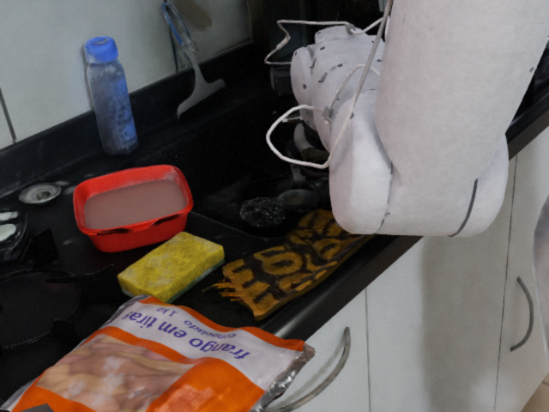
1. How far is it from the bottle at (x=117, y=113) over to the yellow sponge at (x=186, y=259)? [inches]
13.8 inches
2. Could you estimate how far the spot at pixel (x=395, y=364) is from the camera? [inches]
36.3 inches
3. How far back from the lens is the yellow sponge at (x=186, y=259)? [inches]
30.6 inches
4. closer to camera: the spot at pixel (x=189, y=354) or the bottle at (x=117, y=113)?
the spot at pixel (x=189, y=354)
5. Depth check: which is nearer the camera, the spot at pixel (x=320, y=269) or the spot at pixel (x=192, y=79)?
the spot at pixel (x=320, y=269)
